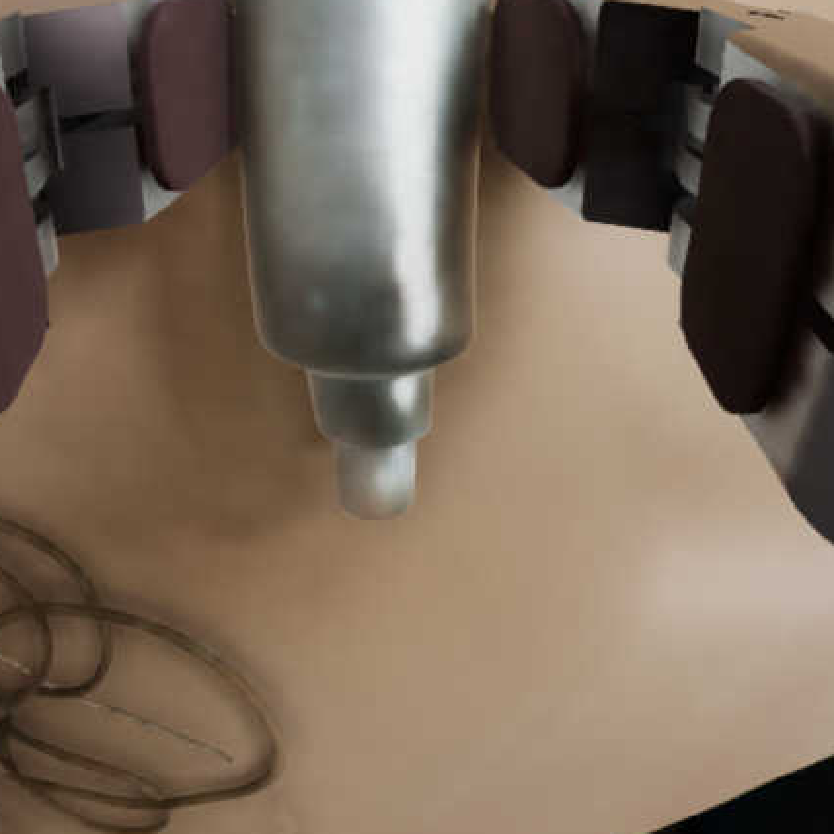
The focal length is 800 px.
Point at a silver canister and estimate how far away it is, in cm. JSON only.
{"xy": [324, 82], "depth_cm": 12.1}
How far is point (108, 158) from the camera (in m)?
0.11
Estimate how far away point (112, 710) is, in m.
0.22
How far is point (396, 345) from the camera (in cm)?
13.2
